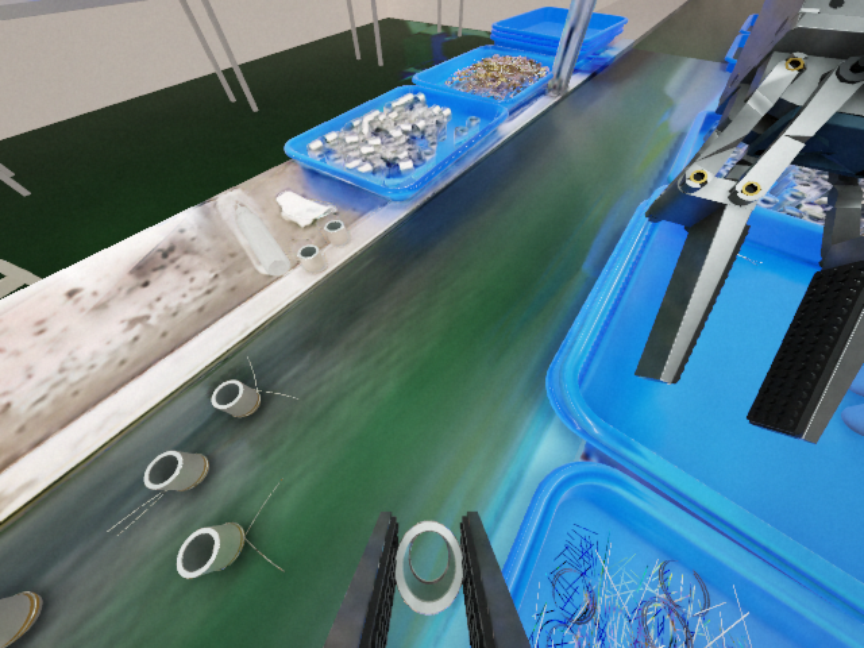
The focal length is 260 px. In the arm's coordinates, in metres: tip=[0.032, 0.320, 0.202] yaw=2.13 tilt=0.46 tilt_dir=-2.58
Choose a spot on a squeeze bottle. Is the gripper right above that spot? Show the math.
Squeeze bottle: pixel (263, 251)
Where the gripper would land: (430, 518)
Gap right in the picture ≈ -0.199 m
Gap up in the picture ≈ 0.258 m
Picture right, in the arm's axes = (cos(yaw), sin(yaw)) = (cos(2.13), sin(2.13)) = (-0.531, 0.848)
Picture up, in the arm's axes = (-sin(yaw), cos(yaw)) = (-0.848, -0.531)
Move = gap right × picture right + gap up × picture up = -0.199 × (-0.531, 0.848) + 0.258 × (-0.848, -0.531) = (-0.113, -0.306) m
New position = tip + move = (0.032, 0.320) + (-0.113, -0.306) = (-0.081, 0.014) m
Length of the move = √((-0.113)² + (-0.306)²) = 0.326 m
Lined up (within 0.02 m)? 0.326 ≥ 0.02, so no
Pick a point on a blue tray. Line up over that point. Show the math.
Blue tray: pixel (582, 498)
Where the gripper would land: (430, 518)
Gap right in the picture ≈ 0.111 m
Gap up in the picture ≈ 0.013 m
Picture right, in the arm's axes = (cos(yaw), sin(yaw)) = (cos(2.13), sin(2.13)) = (-0.531, 0.848)
Picture up, in the arm's axes = (-sin(yaw), cos(yaw)) = (-0.848, -0.531)
Move = gap right × picture right + gap up × picture up = 0.111 × (-0.531, 0.848) + 0.013 × (-0.848, -0.531) = (-0.070, 0.087) m
New position = tip + move = (0.032, 0.320) + (-0.070, 0.087) = (-0.038, 0.407) m
Length of the move = √((-0.070)² + 0.087²) = 0.112 m
Lined up before moving (within 0.02 m)? 0.112 ≥ 0.02, so no
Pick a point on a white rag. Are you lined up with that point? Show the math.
White rag: pixel (297, 204)
Where the gripper would land: (430, 518)
Gap right in the picture ≈ -0.200 m
Gap up in the picture ≈ 0.380 m
Picture right, in the arm's axes = (cos(yaw), sin(yaw)) = (cos(2.13), sin(2.13)) = (-0.531, 0.848)
Picture up, in the arm's axes = (-sin(yaw), cos(yaw)) = (-0.848, -0.531)
Move = gap right × picture right + gap up × picture up = -0.200 × (-0.531, 0.848) + 0.380 × (-0.848, -0.531) = (-0.216, -0.371) m
New position = tip + move = (0.032, 0.320) + (-0.216, -0.371) = (-0.184, -0.051) m
Length of the move = √((-0.216)² + (-0.371)²) = 0.429 m
Lined up (within 0.02 m)? 0.429 ≥ 0.02, so no
